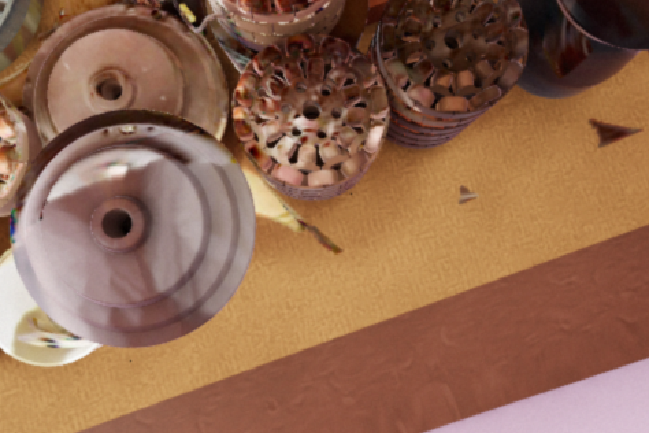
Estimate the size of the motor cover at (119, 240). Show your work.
Actual size ≈ 16.8 cm
Opposite edges: (46, 314), (219, 141)
Size in the image = √((219 - 46)² + (314 - 141)²) = 245 px
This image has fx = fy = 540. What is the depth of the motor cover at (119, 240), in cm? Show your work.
Distance from the camera = focal length · actual size / size in the image = 540 · 16.8 / 245 = 37.0 cm
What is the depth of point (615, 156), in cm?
54.0
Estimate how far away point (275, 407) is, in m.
0.508
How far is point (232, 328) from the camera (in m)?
0.508
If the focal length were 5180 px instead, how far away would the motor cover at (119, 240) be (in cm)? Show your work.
Distance from the camera = focal length · actual size / size in the image = 5180 · 16.8 / 245 = 355.2 cm
